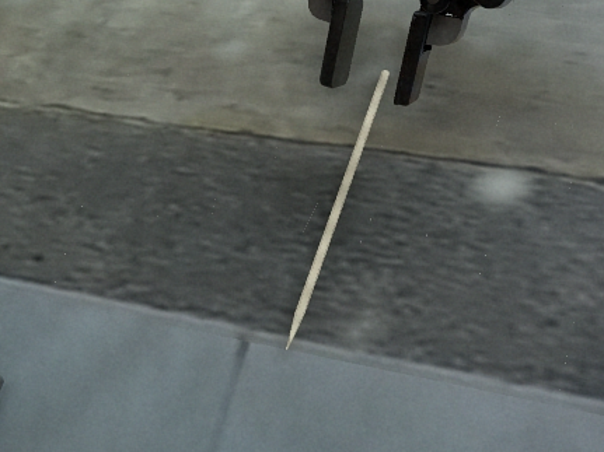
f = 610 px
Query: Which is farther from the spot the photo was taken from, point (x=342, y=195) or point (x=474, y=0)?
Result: Point (x=342, y=195)
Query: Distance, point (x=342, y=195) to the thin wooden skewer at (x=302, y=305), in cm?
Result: 5.4 cm
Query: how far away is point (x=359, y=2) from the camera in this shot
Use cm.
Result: 25.6 cm
